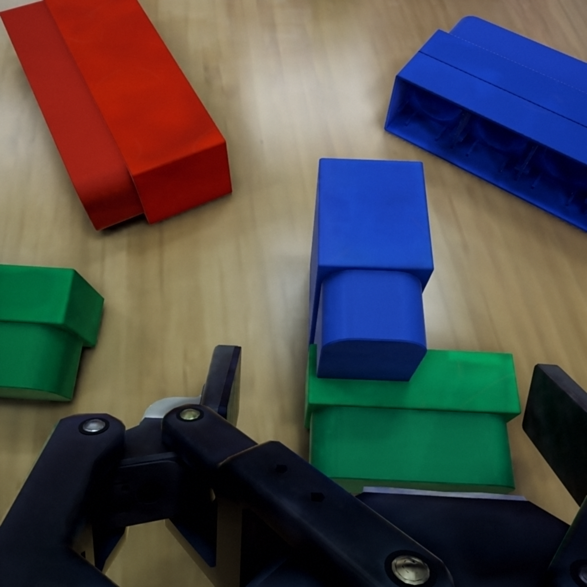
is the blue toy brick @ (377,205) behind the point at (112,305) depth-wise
No
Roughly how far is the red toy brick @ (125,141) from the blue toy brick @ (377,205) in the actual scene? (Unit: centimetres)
~10.7 cm
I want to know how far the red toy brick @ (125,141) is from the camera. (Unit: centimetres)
~20.5 cm
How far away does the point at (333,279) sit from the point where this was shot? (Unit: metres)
~0.146 m
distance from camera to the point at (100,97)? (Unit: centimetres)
~21.6 cm
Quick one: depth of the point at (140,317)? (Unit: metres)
~0.205 m
